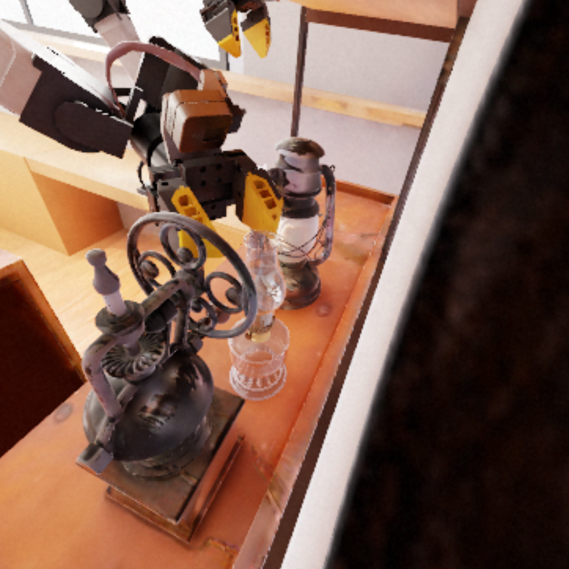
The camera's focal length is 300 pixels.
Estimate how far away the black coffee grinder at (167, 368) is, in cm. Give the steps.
Physical size ≈ 21.2 cm
Edges: (160, 526), (174, 214)
Size in the image = √((174 − 160)² + (526 − 214)²) = 312 px
Depth = focal length × physical size ÷ size in the image = 300 × 21.2 ÷ 312 = 20.4 cm
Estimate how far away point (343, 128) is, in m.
1.624
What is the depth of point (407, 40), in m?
1.479
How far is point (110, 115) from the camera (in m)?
0.278
